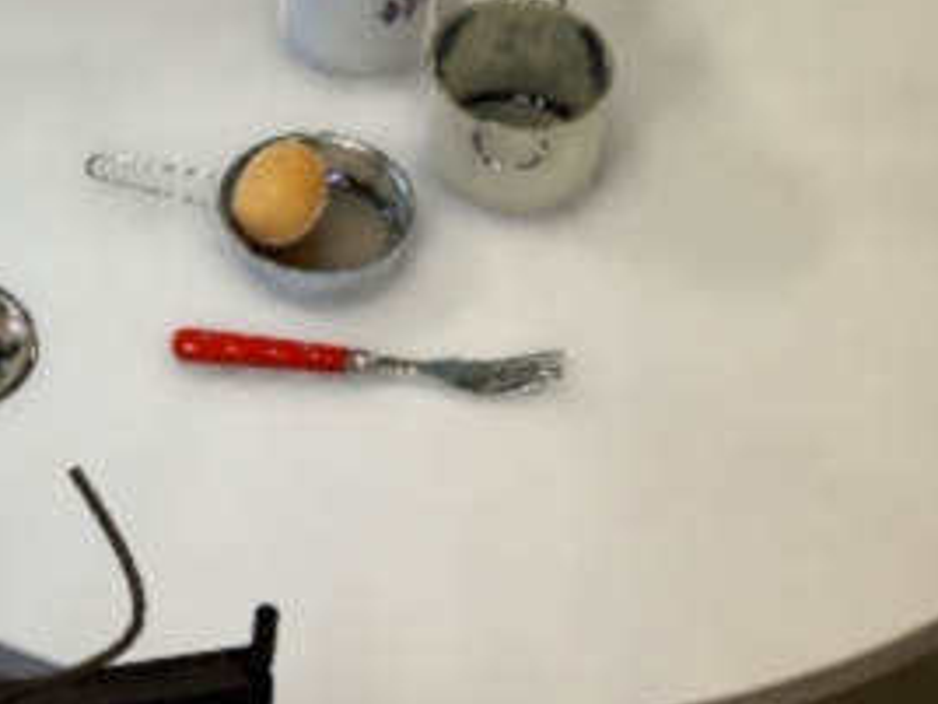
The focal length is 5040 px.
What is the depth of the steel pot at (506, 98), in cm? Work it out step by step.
Real size ≈ 9.1 cm
Opposite edges: (427, 95), (605, 103)
Size in the image = √((605 − 427)² + (103 − 95)²) = 178 px
Depth = focal length × real size ÷ size in the image = 5040 × 9.1 ÷ 178 = 257.7 cm
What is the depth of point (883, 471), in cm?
247.9
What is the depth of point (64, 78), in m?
2.633
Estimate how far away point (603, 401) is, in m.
2.499
